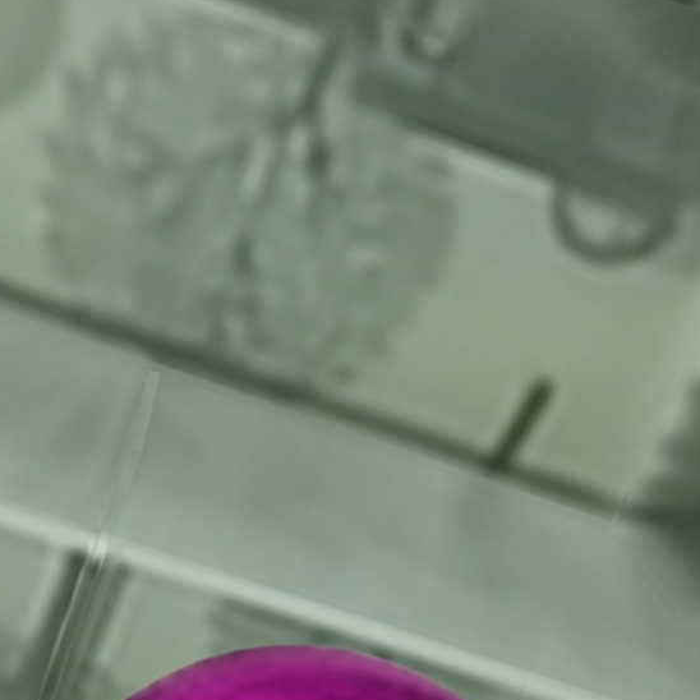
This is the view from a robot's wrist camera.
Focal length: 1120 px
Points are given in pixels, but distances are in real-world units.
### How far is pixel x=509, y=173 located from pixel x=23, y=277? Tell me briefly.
Around 62 mm, point to point.

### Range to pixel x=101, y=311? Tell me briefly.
It's roughly 142 mm from the lens.

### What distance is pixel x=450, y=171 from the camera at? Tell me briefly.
I'd estimate 142 mm.

